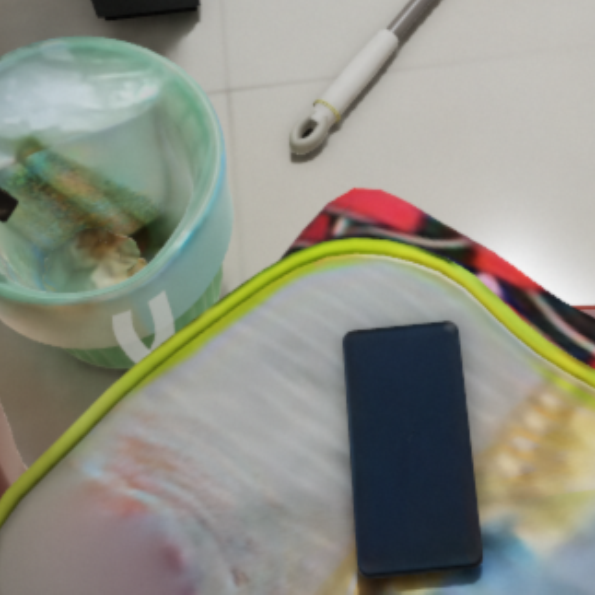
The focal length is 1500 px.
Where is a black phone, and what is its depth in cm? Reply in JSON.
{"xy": [430, 535], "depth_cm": 85.2}
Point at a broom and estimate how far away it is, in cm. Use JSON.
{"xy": [315, 116], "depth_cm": 151.5}
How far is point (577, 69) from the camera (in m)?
1.556
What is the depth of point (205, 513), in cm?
88.2
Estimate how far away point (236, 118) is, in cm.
154.9
